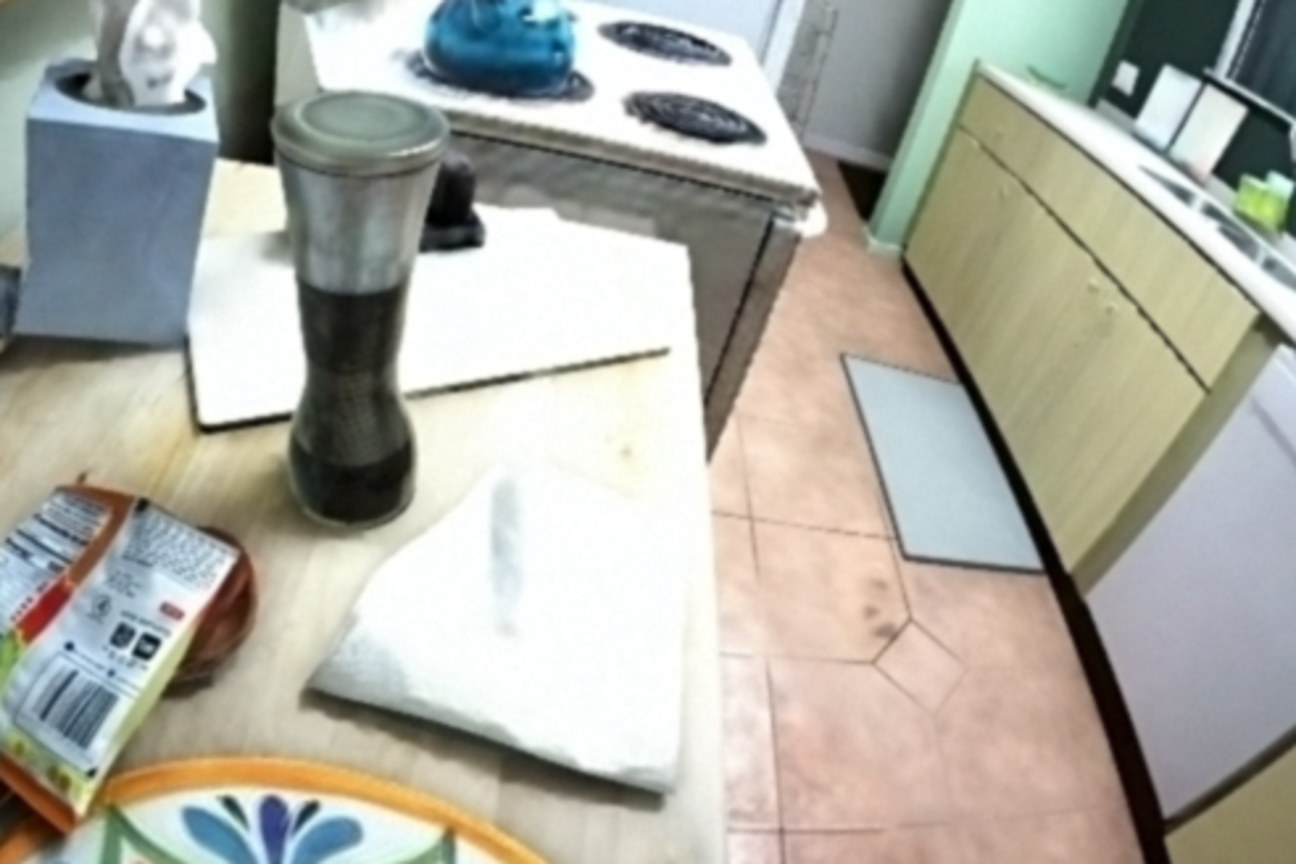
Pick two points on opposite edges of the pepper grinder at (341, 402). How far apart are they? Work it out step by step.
Actual size ≈ 4.8 cm
Edges: (297, 402), (405, 404)
Size in pixels = √((405 - 297)² + (404 - 402)²) = 108 px
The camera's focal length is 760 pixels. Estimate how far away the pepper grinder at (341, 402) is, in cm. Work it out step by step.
Depth = focal length × actual size / size in pixels = 760 × 4.8 / 108 = 33.8 cm
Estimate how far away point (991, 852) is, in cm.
107.2
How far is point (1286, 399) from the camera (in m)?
1.005
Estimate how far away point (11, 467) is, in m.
0.307
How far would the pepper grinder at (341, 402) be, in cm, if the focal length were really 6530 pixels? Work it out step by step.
Depth = focal length × actual size / size in pixels = 6530 × 4.8 / 108 = 290.2 cm
